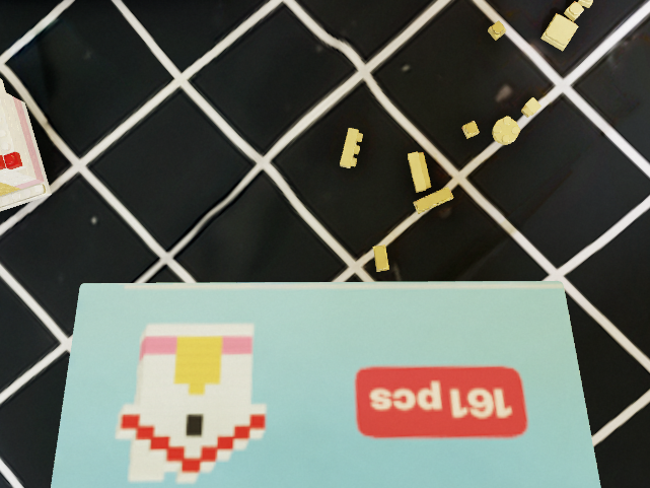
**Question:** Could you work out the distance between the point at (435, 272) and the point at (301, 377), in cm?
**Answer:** 14.9

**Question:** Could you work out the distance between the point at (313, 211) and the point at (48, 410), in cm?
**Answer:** 10.7

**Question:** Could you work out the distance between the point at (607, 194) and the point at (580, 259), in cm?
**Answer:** 2.1

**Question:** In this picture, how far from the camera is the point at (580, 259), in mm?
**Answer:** 274

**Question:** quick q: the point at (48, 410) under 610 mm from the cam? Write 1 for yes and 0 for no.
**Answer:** 1

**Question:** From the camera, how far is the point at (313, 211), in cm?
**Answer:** 28.1

